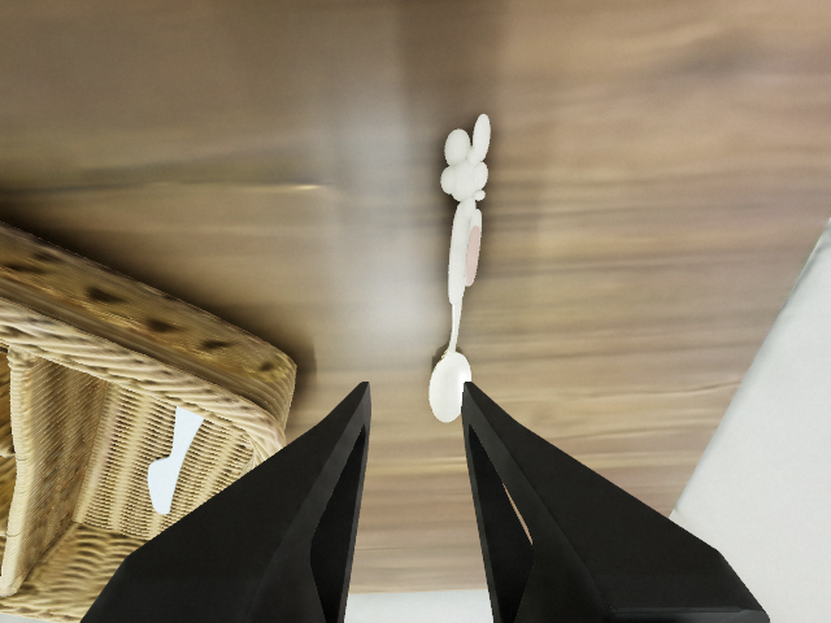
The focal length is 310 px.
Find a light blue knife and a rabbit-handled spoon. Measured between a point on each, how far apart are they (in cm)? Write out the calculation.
Light blue knife: pixel (157, 471), depth ≈ 25.3 cm
Rabbit-handled spoon: pixel (447, 400), depth ≈ 22.4 cm
Difference across the image ≈ 24.2 cm
Depth difference = 25.3 − 22.4 = 2.9 cm
Straight-line distance = √(difference across the image² + depth difference²) = √(24.2² + 2.9²) = 24.4 cm
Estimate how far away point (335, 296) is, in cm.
19.6
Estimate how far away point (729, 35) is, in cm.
14.0
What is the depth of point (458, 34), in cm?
13.9
